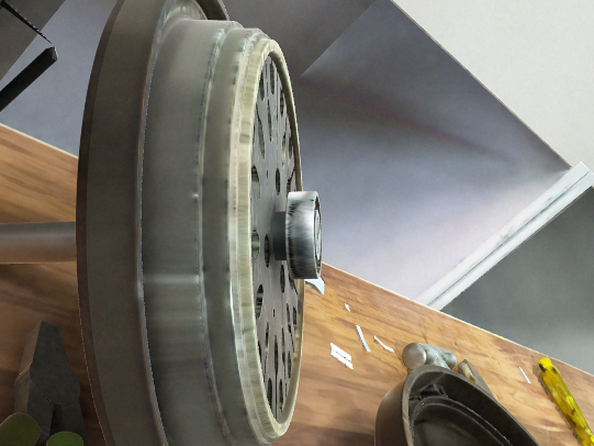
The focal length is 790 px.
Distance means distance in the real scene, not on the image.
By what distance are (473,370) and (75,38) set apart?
53.3cm

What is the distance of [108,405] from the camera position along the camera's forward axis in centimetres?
23.5

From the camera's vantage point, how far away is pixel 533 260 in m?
1.467

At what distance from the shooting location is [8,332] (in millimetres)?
327

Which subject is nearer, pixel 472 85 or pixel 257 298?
pixel 257 298

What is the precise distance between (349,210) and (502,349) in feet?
0.736

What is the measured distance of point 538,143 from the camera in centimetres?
74.9

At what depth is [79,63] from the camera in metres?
0.874

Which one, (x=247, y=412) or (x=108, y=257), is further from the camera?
(x=247, y=412)

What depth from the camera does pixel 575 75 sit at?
2.047 feet

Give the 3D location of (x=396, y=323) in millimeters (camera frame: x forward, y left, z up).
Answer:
(646, -82, -83)

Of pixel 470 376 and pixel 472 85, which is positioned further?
pixel 472 85

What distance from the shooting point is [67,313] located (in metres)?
0.361

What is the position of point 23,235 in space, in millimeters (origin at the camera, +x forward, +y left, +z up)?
(326, 110, -5)

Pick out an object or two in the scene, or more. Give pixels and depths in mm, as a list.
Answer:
- fan motor (195, 108): 250 mm
- yellow handled screwdriver (571, 412): 803 mm

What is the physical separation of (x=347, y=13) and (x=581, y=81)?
384mm

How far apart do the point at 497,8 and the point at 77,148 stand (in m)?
0.580

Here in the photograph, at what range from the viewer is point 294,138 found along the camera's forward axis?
37.9cm
